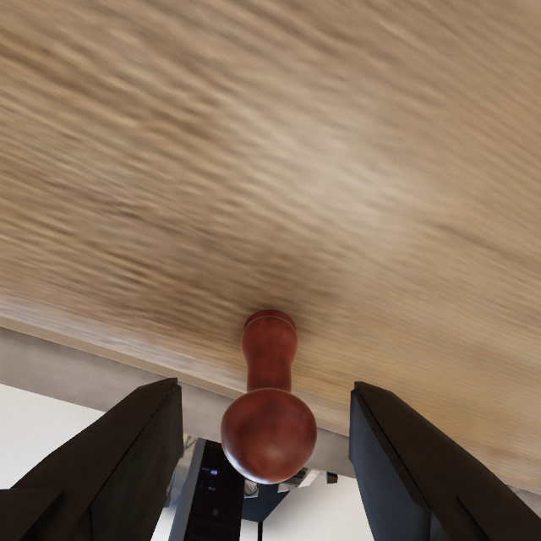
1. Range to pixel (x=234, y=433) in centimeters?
Around 6.7 centimetres.
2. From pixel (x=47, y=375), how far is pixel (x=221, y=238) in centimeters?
Around 11.1 centimetres.
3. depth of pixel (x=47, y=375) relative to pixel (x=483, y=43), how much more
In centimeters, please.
Around 4.9 centimetres.
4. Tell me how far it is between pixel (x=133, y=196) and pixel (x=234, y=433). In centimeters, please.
Around 8.4 centimetres.
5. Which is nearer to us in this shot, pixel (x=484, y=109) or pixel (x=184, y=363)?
Pixel (x=484, y=109).
